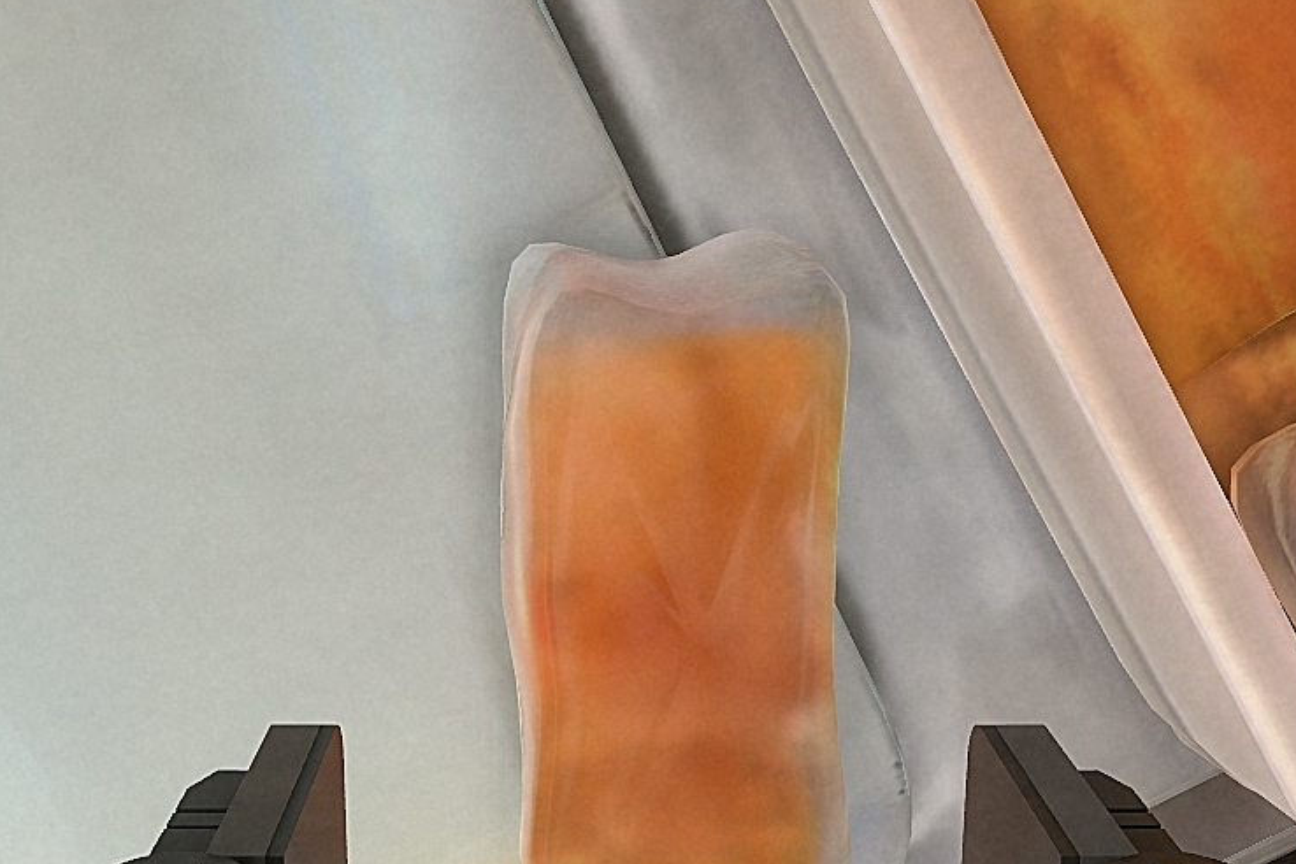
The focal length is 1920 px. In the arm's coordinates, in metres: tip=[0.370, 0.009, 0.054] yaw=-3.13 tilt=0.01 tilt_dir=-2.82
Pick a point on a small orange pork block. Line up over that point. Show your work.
Small orange pork block: at (655, 610)
Spot straight below the gripper: (638, 666)
Gap right in the image ≈ 0.002 m
Gap up in the image ≈ 0.008 m
Image right, in the arm's axes = (cos(yaw), sin(yaw)) = (cos(-3.13), sin(-3.13)) = (-1.000, -0.012)
Image up, in the arm's axes = (-sin(yaw), cos(yaw)) = (0.012, -1.000)
Move = gap right · image right + gap up · image up = 0.002 · (-1.000, -0.012) + 0.008 · (0.012, -1.000) = (-0.002, -0.008) m
New position = tip + move = (0.370, 0.009) + (-0.002, -0.008) = (0.368, 0.001) m
Length of the move = √((-0.002)² + (-0.008)²) = 0.008 m
Lined up before moving (within 0.02 m)? 0.008 < 0.02, so yes
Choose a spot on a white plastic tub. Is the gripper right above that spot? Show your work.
White plastic tub: at (1131, 529)
Spot straight below the gripper: (638, 666)
Gap right in the image ≈ 0.069 m
Gap up in the image ≈ 0.012 m
Image right, in the arm's axes = (cos(yaw), sin(yaw)) = (cos(-3.13), sin(-3.13)) = (-1.000, -0.012)
Image up, in the arm's axes = (-sin(yaw), cos(yaw)) = (0.012, -1.000)
Move = gap right · image right + gap up · image up = 0.069 · (-1.000, -0.012) + 0.012 · (0.012, -1.000) = (-0.069, -0.013) m
New position = tip + move = (0.370, 0.009) + (-0.069, -0.013) = (0.301, -0.004) m
Length of the move = √((-0.069)² + (-0.013)²) = 0.070 m
Lined up (within 0.02 m)? 0.070 ≥ 0.02, so no
